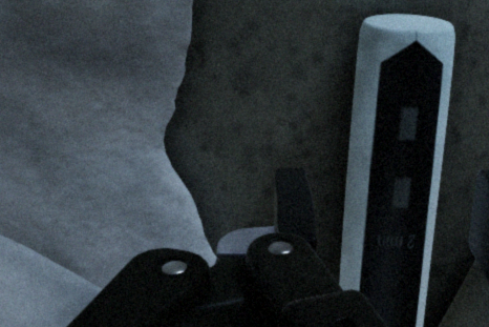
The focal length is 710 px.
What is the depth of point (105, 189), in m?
0.17
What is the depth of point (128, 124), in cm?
16.9
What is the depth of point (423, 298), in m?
0.20
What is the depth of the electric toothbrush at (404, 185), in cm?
18.5
